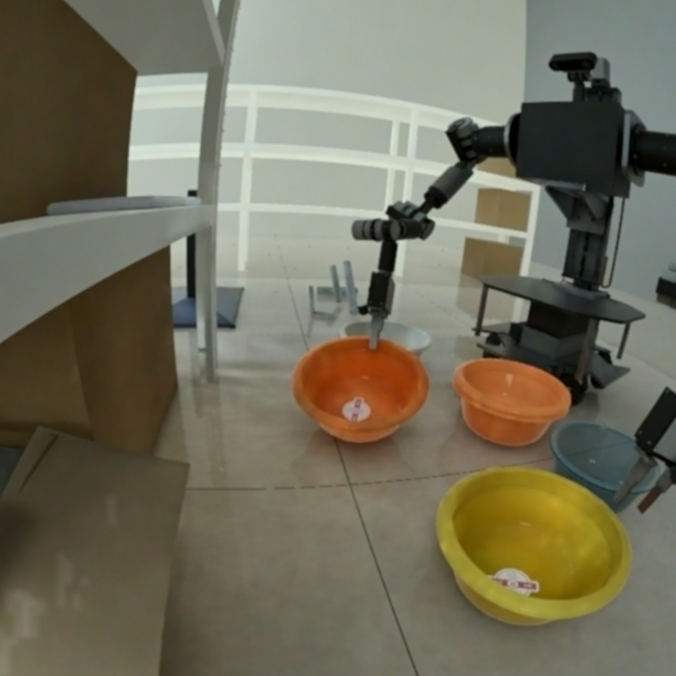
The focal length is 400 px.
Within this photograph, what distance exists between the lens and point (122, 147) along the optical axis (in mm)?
755

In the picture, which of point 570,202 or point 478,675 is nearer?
point 478,675

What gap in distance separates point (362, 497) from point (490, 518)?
0.234 metres

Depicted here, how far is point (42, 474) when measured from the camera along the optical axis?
35.9 centimetres

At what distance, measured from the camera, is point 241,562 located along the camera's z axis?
0.518 metres

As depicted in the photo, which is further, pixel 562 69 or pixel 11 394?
pixel 562 69

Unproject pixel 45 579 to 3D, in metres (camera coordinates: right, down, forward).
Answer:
(-0.269, 0.214, 0.241)

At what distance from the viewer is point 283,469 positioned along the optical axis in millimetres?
748

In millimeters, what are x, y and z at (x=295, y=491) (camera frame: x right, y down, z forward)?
(-81, 282, 690)

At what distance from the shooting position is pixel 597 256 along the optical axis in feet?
3.567

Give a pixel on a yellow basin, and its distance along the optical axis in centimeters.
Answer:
[542, 568], 50.3 centimeters

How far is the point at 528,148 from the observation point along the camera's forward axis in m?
1.004

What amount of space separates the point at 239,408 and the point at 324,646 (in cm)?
65.0

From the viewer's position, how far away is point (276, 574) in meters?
0.505

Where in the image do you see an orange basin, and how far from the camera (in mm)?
(377, 395), 973 mm

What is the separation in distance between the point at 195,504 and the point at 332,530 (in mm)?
246

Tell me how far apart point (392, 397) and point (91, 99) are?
93.8 centimetres

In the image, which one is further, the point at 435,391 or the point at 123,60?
the point at 435,391

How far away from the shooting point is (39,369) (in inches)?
17.34
